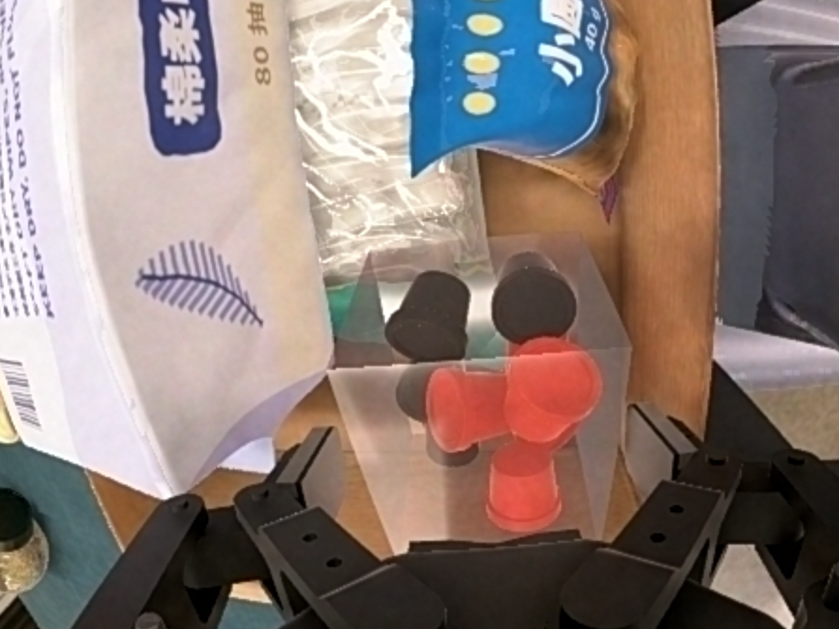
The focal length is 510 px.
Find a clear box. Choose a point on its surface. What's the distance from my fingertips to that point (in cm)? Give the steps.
Where the fingertips would meet: pixel (484, 438), depth ≈ 15.3 cm
Clear box: pixel (502, 340), depth ≈ 14.1 cm
Ahead = object depth - fingertip depth = 14.1 - 15.3 = -1.2 cm
Right of the fingertips ≈ 0.4 cm
Down from the fingertips ≈ -3.0 cm
Total distance = √(ahead² + right² + down²) = √((-1.2)² + 0.4² + (-3.0)²) = 3.3 cm
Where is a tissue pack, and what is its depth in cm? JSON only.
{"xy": [196, 316], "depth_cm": 13.1}
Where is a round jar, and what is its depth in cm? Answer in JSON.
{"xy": [12, 569], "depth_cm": 30.9}
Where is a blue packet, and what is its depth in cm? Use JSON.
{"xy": [569, 96], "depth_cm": 14.1}
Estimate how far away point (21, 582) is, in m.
0.317
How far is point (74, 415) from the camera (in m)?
0.118
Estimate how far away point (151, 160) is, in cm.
11.1
